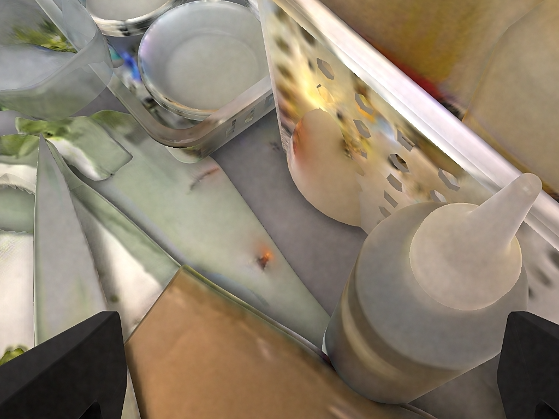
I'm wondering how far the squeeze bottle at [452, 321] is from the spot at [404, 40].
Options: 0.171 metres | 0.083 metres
0.083 metres
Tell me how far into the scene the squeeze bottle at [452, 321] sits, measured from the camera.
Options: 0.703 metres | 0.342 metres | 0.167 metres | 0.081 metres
0.167 metres
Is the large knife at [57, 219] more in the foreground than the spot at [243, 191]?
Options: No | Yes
Yes
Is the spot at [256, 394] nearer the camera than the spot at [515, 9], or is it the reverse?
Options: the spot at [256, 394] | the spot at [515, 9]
the spot at [515, 9]
